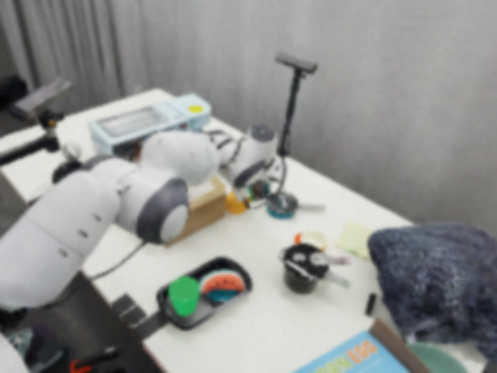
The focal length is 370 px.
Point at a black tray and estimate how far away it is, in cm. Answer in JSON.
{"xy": [165, 302], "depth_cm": 97.4}
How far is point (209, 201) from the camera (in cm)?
117.5
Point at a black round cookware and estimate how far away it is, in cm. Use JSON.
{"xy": [308, 263], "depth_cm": 100.0}
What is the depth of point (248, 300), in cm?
101.5
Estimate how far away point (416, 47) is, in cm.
127.0
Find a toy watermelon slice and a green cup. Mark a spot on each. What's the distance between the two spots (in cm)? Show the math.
Toy watermelon slice: at (231, 283), depth ≈ 100.7 cm
Green cup: at (182, 288), depth ≈ 98.7 cm
Gap across the image ≈ 12.8 cm
Depth gap = 100.7 - 98.7 = 2.0 cm
Straight-line distance = √(gap across the image² + depth gap²) = √(12.8² + 2.0²) = 13.0 cm
